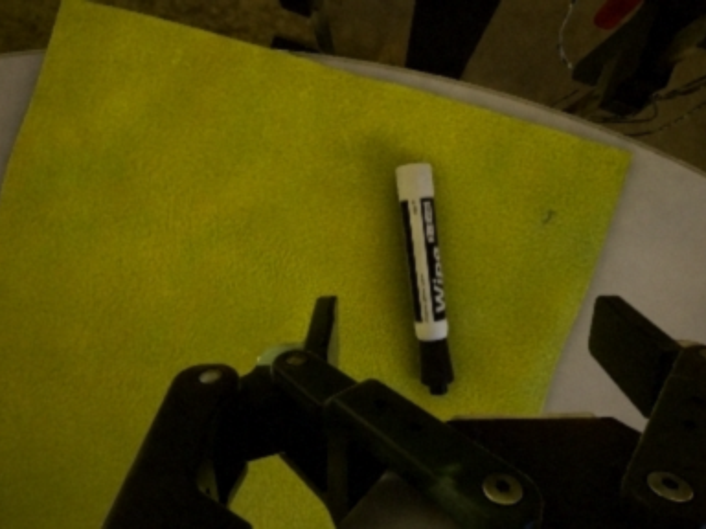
If I'm looking through this camera, how far away is the point at (374, 210) in centimeters? Roughly is fine. Write numbers in words. Answer: twenty-six centimetres
If I'm looking through this camera, how far away is the point at (565, 524) in centimeters? Roughly is fine. Write numbers in words. Answer: seven centimetres
If I'm looking through this camera, how far away is the point at (705, 206) in centimeters? Roughly is fine. Write numbers in words. Answer: twenty-five centimetres
If I'm looking through this camera, how far away is the point at (552, 13) in centimeters? Roughly is fine. Write numbers in words. Answer: ninety-three centimetres
If I'm looking through this camera, how far away is the point at (482, 184) in centimeters? Roughly is fine. Write numbers in words. Answer: twenty-six centimetres
If I'm looking through this camera, how far away is the point at (605, 33) in centimeters? Roughly is fine. Write numbers in words. Answer: ninety-three centimetres
Please report the distance between the lens and the point at (13, 215). [centimeters] Roughly is fine. Write numbers in words. Answer: twenty-seven centimetres
Please estimate how far the point at (552, 13) lies from the point at (482, 184). [centimeters] Roughly is fine. Write numbers in words. Answer: eighty-eight centimetres
